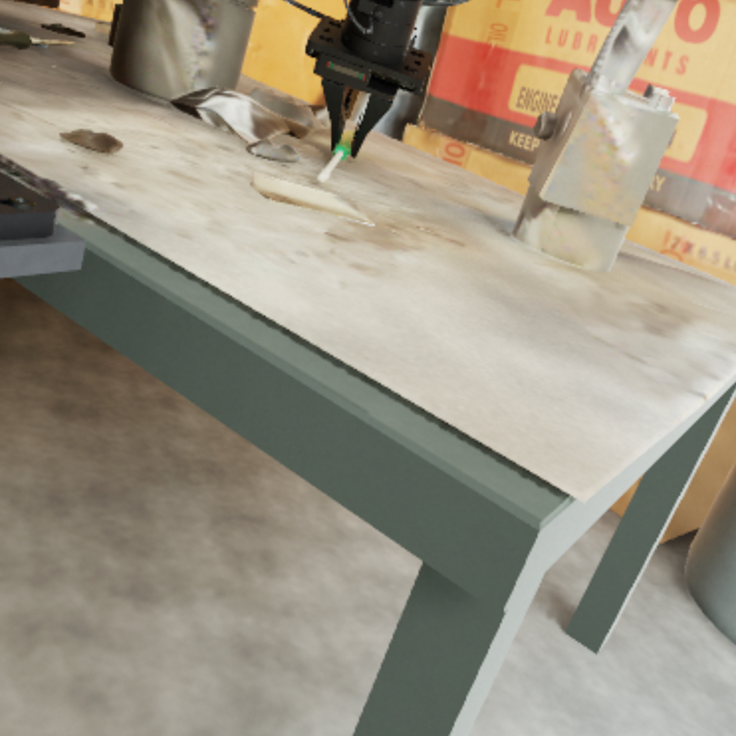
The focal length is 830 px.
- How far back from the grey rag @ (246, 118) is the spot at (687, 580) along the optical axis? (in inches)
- 14.8in
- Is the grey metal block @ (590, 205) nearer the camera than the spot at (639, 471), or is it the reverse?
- the spot at (639, 471)
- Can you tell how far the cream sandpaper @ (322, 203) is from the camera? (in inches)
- 22.3in
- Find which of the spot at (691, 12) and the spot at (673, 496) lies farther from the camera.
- the spot at (691, 12)
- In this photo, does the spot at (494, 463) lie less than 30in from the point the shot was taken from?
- yes
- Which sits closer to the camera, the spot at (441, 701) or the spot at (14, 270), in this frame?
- the spot at (14, 270)
